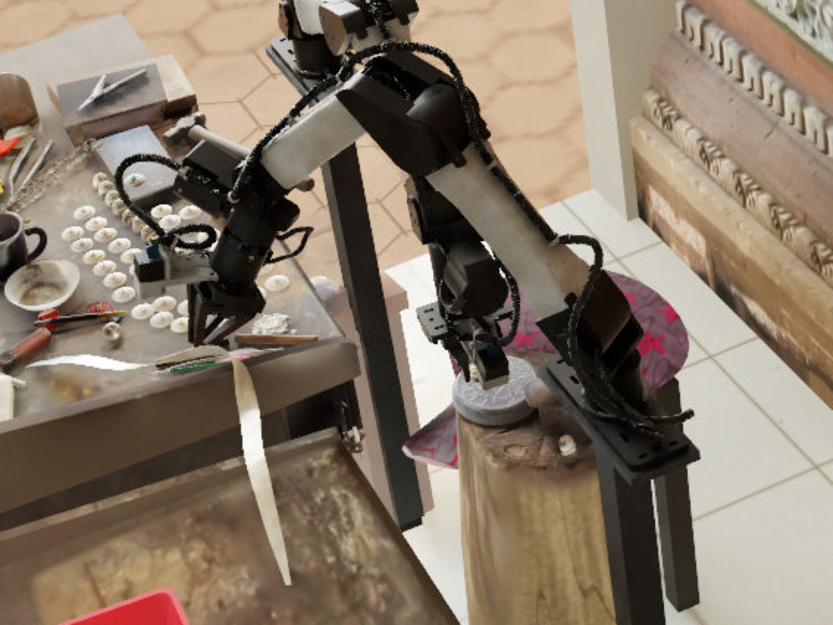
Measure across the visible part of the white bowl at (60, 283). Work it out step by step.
Real size ≈ 8.8 cm
Edges: (6, 284), (77, 284)
Size in the image = 77 − 6 = 71 px
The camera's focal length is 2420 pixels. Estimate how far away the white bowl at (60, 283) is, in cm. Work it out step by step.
Distance = focal length × real size ÷ size in the image = 2420 × 8.8 ÷ 71 = 299.9 cm
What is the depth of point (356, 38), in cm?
279.3
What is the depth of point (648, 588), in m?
2.699
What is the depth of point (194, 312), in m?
2.773
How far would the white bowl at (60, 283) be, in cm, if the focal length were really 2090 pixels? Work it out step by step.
Distance = focal length × real size ÷ size in the image = 2090 × 8.8 ÷ 71 = 259.0 cm
